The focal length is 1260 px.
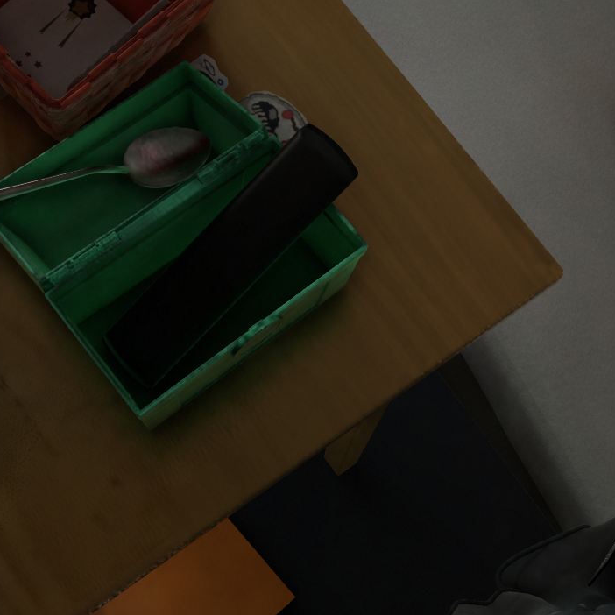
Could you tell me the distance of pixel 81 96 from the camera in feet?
1.983

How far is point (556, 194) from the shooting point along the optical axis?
1.259 m

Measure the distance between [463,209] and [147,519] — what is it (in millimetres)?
236

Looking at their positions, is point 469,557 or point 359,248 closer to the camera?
point 359,248

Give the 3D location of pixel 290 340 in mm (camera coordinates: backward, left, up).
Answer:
(-658, 9, -17)

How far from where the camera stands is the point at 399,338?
2.173 ft

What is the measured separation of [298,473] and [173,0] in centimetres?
56.9

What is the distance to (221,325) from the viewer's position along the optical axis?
2.148 ft

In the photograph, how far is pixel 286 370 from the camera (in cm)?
65.3

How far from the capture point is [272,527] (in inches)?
45.36

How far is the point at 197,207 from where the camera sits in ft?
2.056

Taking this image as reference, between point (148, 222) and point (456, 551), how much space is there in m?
0.645

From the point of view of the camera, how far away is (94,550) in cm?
62.0

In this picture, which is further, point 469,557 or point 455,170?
point 469,557

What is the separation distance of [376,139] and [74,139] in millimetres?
165

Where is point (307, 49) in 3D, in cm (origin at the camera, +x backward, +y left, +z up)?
(-71.0, 0.0, 14.7)

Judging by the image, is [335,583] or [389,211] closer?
[389,211]

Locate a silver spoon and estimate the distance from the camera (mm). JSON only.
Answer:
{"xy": [166, 164], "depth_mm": 674}
